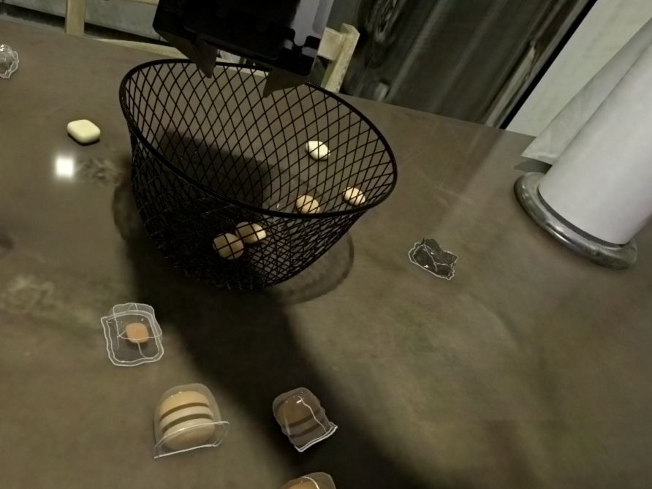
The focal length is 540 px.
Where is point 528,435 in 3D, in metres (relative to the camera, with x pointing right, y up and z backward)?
(0.154, -0.146, -0.407)

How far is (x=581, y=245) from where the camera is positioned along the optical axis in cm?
67.4

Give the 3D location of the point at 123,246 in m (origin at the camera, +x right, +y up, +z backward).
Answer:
(-0.145, -0.002, -0.382)

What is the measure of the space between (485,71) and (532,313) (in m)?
0.609

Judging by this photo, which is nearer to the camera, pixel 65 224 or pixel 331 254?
pixel 65 224

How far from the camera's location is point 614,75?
700 millimetres

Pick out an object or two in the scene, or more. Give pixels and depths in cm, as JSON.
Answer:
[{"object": "black wire basket", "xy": [136, 133], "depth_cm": 29.8}, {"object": "wrapped food", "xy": [187, 421], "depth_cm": 26.9}, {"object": "clear plastic packaging", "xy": [143, 336], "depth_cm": 31.2}]

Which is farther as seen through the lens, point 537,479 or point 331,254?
point 331,254

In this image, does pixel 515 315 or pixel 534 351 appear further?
pixel 515 315

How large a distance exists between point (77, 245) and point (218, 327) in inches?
4.42

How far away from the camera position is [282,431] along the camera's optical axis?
0.322 m

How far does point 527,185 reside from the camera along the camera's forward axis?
741mm

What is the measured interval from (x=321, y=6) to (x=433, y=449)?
28.3 cm

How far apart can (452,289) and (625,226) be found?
0.299m

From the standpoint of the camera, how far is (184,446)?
0.285 m

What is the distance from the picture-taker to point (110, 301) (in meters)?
0.342

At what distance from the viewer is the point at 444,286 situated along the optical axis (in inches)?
20.03

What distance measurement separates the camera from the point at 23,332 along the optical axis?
0.302 m
